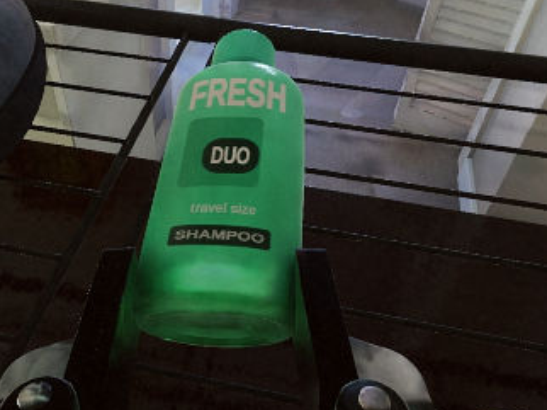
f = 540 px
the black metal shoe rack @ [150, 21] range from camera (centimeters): 27
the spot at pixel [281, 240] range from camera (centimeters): 12
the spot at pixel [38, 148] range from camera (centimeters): 41
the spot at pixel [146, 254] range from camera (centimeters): 12
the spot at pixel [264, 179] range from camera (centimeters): 13
